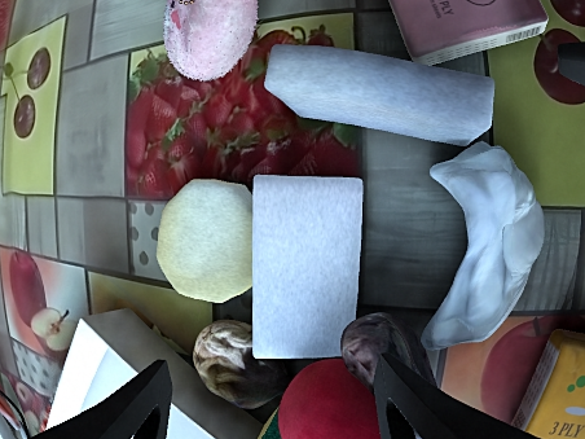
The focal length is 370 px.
Query: Distance between end-effector fingertips and the white rectangular block seen at column 289, row 279?
Result: 6.4 centimeters
Query: To get the tool pointing straight at the crumpled white cloth seen at column 509, row 236, which way do I go and by how much?
Result: right by 9.7 centimeters, up by 2.9 centimeters
Query: Give the lateral move that would center the gripper on the pink plush pendant seen at column 193, row 38.
Result: left by 3.8 centimeters
Query: hand lined up w/ the surface at column 289, row 381 to within 3 centimeters?
Result: nope
Query: In this picture, how far from the camera is the surface at column 289, row 381?
Result: 18.8 centimeters
Query: How far to go forward till I'm level with the pink plush pendant seen at column 193, row 38?
Result: 9.5 centimeters
Query: Still short of the crumpled white cloth seen at column 509, row 236 after the jaws advance 8 centimeters straight ahead?
Result: nope
